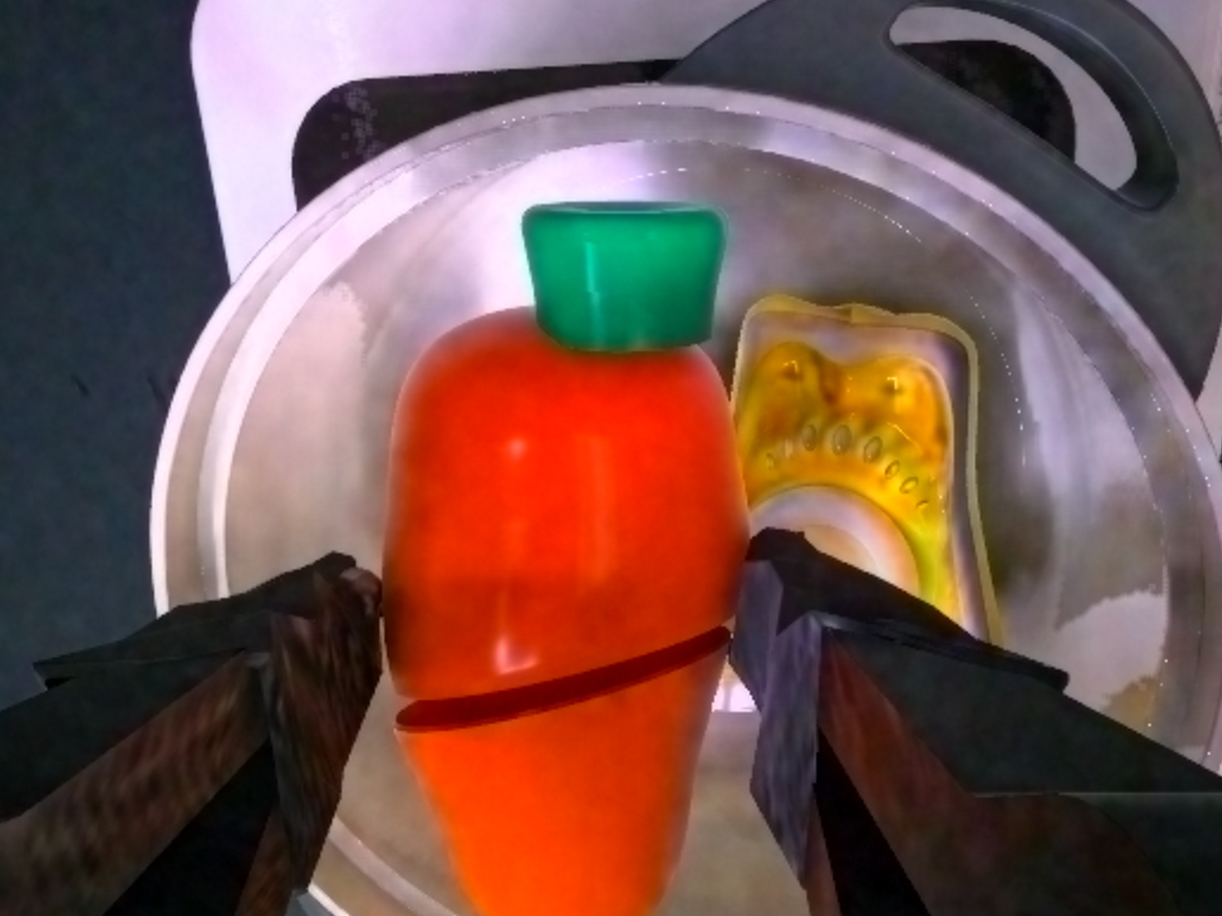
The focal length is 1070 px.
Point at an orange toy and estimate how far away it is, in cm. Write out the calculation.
Position in the image: (525, 542)
Edge pixels: (565, 202), (565, 676)
Size in pixels = 676 - 202 = 474 px
Actual size ≈ 4.1 cm
Depth = focal length · actual size / size in pixels = 1070 · 4.1 / 474 = 9.3 cm
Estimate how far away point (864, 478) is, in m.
0.144
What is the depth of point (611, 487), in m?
0.091
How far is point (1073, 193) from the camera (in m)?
0.099
